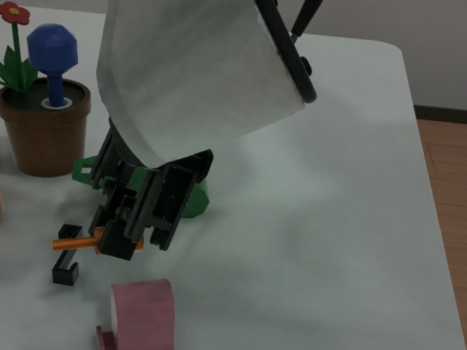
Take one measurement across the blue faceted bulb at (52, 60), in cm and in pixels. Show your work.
Real span: about 5.7 cm
Edges: (50, 23), (56, 107)
Span in the image = sqrt((56 - 50)^2 + (107 - 23)^2) = 84 px
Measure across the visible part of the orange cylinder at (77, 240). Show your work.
Real span: about 2.5 cm
Edges: (51, 240), (98, 240)
Span in the image = 98 - 51 = 47 px
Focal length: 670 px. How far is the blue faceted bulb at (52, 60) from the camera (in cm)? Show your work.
Depth = focal length * real span / span in the image = 670 * 5.7 / 84 = 45.5 cm
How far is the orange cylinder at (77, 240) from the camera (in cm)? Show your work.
Depth = focal length * real span / span in the image = 670 * 2.5 / 47 = 35.6 cm
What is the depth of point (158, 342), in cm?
33.8
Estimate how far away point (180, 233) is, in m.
0.439
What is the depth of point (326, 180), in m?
0.505
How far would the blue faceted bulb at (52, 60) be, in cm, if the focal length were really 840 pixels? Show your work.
Depth = focal length * real span / span in the image = 840 * 5.7 / 84 = 57.0 cm
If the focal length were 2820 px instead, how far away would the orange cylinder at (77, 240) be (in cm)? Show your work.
Depth = focal length * real span / span in the image = 2820 * 2.5 / 47 = 150.0 cm
